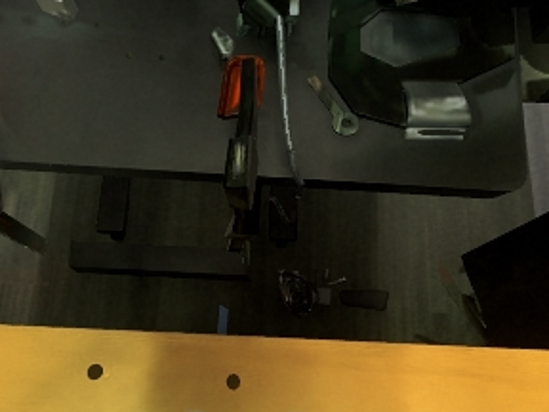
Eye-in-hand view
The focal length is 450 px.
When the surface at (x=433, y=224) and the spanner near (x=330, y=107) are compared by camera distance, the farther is the surface at (x=433, y=224).
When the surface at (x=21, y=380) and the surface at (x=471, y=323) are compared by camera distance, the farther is the surface at (x=471, y=323).
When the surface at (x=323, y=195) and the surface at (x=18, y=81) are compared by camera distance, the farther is the surface at (x=323, y=195).
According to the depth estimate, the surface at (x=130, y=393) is 10 inches from the camera.
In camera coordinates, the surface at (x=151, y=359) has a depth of 10 inches.
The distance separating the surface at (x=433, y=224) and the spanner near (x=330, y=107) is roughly 38 inches.
